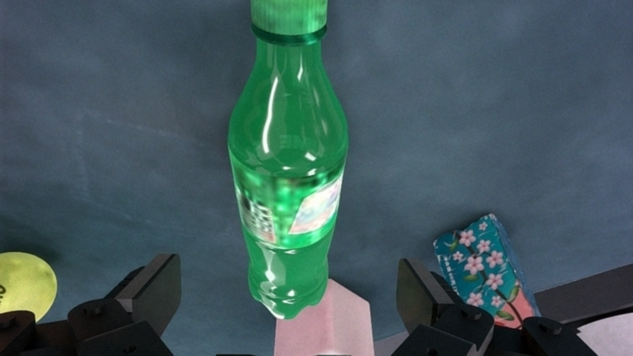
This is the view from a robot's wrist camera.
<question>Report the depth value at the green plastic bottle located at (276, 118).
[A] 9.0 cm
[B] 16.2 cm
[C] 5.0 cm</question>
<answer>B</answer>
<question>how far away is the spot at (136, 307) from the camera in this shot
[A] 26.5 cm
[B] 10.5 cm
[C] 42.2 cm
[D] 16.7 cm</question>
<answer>B</answer>
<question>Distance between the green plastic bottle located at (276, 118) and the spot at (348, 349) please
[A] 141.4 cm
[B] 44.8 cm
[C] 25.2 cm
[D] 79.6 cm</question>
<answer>C</answer>
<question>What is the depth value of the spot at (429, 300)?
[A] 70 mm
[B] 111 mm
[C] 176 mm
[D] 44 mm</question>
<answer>B</answer>
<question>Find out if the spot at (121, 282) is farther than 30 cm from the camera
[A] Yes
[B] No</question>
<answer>B</answer>
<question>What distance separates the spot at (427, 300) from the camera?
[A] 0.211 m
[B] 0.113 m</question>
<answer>B</answer>
